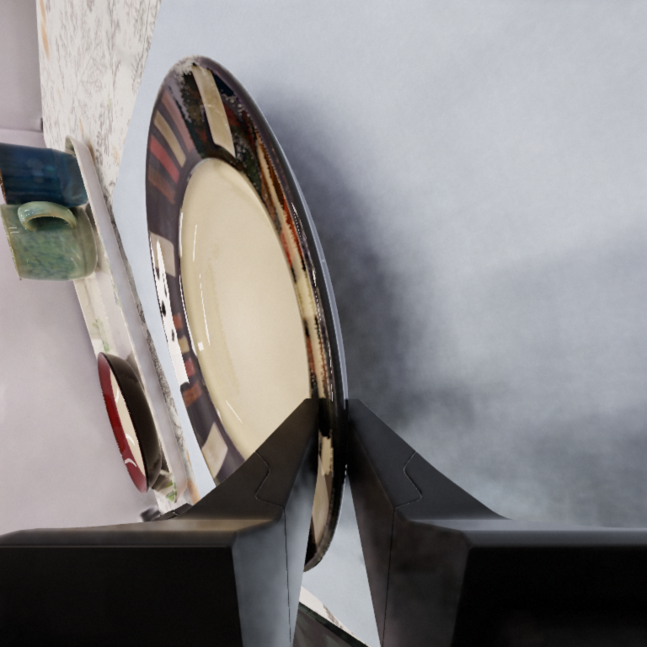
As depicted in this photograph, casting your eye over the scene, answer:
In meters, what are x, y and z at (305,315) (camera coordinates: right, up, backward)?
(-0.005, 0.002, -0.104)

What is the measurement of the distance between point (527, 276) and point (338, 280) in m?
0.071

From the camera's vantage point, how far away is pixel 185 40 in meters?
0.192

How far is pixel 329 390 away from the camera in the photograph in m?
0.085

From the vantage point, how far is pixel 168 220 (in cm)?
22.0

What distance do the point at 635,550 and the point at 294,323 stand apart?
119 millimetres

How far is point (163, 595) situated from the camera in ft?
0.118

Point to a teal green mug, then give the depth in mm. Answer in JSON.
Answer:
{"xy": [42, 234], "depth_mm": 422}

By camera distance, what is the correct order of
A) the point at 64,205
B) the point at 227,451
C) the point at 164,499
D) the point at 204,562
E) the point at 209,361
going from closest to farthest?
the point at 204,562 < the point at 227,451 < the point at 209,361 < the point at 64,205 < the point at 164,499

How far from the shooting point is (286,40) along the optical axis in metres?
0.136

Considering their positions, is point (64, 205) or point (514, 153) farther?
point (64, 205)

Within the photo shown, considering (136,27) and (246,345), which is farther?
(136,27)

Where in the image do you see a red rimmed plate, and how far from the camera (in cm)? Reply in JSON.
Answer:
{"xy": [136, 441], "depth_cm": 54.3}

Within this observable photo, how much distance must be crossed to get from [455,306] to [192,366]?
20.1 cm

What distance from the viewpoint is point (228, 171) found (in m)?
0.148

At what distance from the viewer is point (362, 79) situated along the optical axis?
0.114 meters

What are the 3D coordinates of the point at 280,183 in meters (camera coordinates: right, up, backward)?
(-0.010, 0.034, -0.085)

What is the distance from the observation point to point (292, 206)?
8.3 centimetres

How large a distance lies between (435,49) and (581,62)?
1.49 inches
